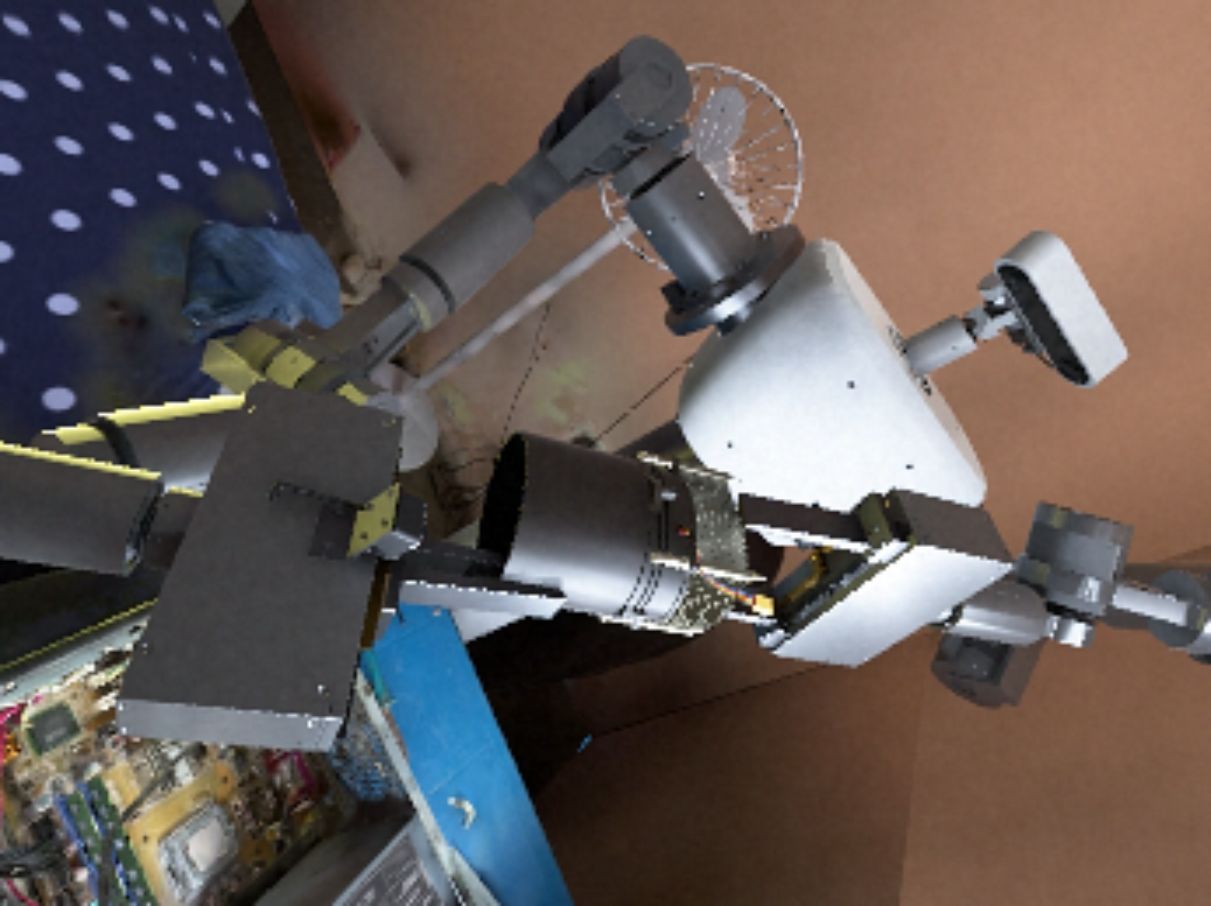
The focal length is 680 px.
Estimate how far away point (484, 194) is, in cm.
66.6
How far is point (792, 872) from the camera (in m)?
0.982
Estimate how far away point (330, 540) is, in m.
0.322
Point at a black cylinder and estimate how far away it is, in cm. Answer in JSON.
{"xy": [533, 494], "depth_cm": 36.4}
